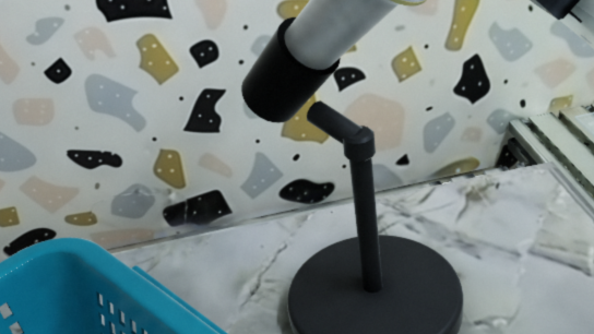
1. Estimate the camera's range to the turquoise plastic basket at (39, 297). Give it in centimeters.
38.2 cm
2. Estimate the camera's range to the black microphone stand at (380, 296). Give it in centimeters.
43.7 cm
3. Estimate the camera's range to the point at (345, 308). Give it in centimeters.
43.3 cm
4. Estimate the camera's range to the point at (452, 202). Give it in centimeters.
53.6 cm
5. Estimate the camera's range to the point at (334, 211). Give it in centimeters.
54.6 cm
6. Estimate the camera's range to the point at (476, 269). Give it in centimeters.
47.4 cm
